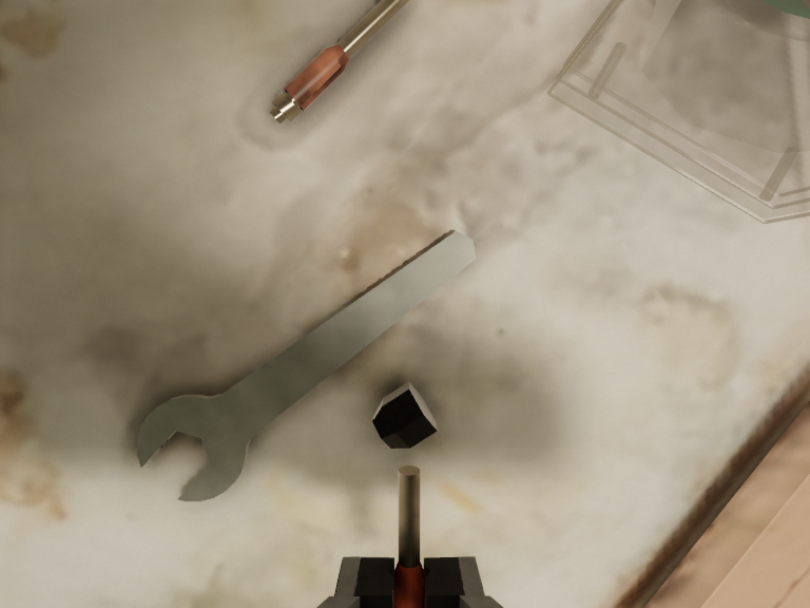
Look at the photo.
- fingertips to the small black nut, full move in tool frame pls
Answer in metres.
- left 0.002 metres, then up 0.042 metres, then forward 0.022 metres
- Is the large grey wrench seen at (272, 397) beyond where the jaws end up after a 0.07 metres advance along their pointing direction?
- no
- Give me the side offset to the large grey wrench, measured from the fingertips. Answer in metres.
- left 0.049 metres
